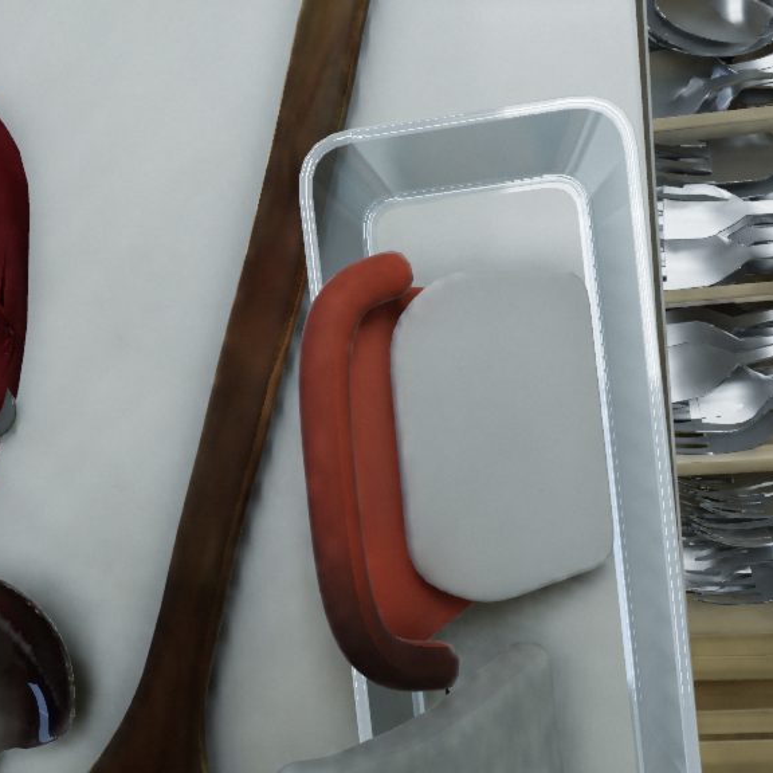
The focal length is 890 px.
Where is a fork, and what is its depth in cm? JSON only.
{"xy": [678, 222], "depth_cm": 36.0}
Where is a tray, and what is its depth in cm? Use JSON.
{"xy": [336, 222], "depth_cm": 17.9}
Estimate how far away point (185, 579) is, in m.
0.207
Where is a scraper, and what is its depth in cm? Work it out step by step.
Pixel: (491, 529)
Edge pixels: (483, 271), (516, 597)
Apparent span = sqrt((516 - 483)**2 + (597 - 271)**2) = 328 px
True span ~ 6.8 cm
Distance = focal length * true span / apparent span = 890 * 6.8 / 328 = 18.5 cm
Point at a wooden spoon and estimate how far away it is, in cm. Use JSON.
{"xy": [273, 278], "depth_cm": 20.4}
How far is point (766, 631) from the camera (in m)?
0.337
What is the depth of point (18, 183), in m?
0.222
